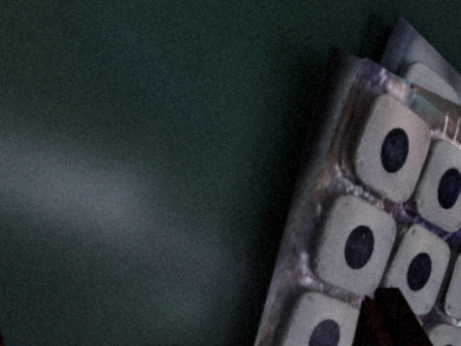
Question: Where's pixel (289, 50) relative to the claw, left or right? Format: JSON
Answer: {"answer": "right"}

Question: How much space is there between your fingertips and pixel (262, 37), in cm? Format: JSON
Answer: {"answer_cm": 17.5}

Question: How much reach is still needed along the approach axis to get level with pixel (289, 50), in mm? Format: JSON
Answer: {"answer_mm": 178}

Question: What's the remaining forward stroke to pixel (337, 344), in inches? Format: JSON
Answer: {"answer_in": 4.5}

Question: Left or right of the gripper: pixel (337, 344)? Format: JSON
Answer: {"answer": "right"}

